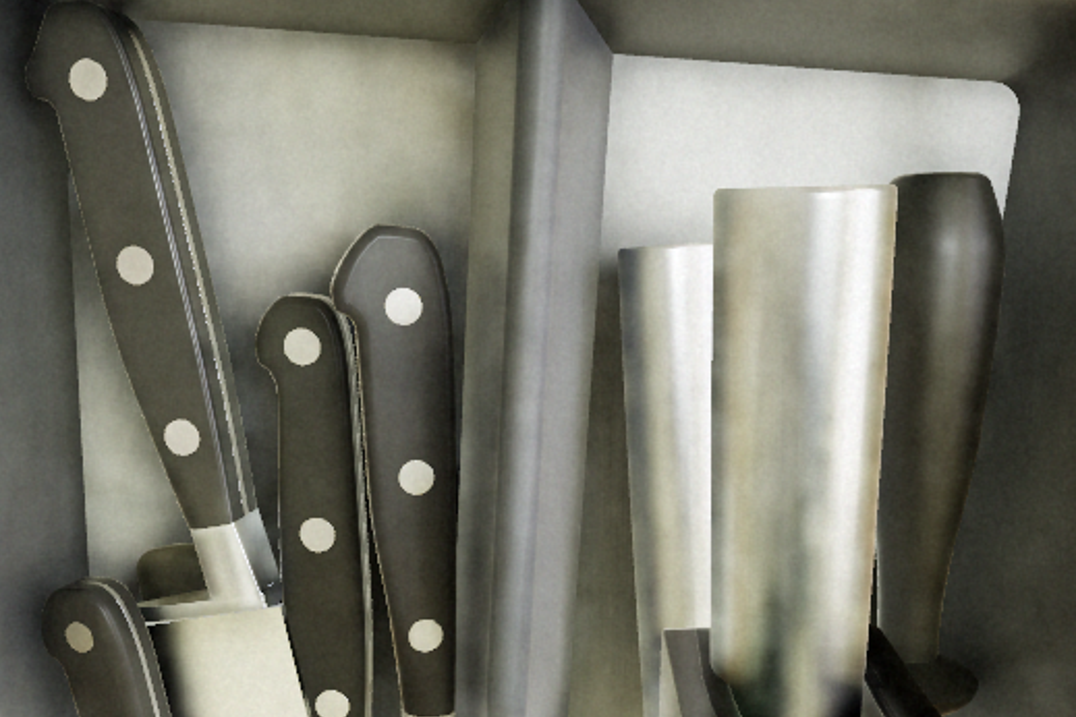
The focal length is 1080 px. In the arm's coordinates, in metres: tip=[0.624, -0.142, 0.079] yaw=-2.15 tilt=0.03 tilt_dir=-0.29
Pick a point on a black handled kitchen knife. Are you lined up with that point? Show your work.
Black handled kitchen knife: pixel (405, 429)
Where the gripper would land: (717, 573)
Error right in the picture ≈ -0.061 m
Error up in the picture ≈ 0.028 m
Picture right, in the arm's axes = (cos(yaw), sin(yaw)) = (cos(-2.15), sin(-2.15)) = (-0.547, -0.837)
Picture up, in the arm's axes = (-sin(yaw), cos(yaw)) = (0.837, -0.547)
Move = error right × picture right + error up × picture up = -0.061 × (-0.547, -0.837) + 0.028 × (0.837, -0.547) = (0.057, 0.036) m
New position = tip + move = (0.624, -0.142) + (0.057, 0.036) = (0.681, -0.106) m
Distance to move = √(0.057² + 0.036²) = 0.067 m
Lined up (within 0.02 m)? 0.067 ≥ 0.02, so no
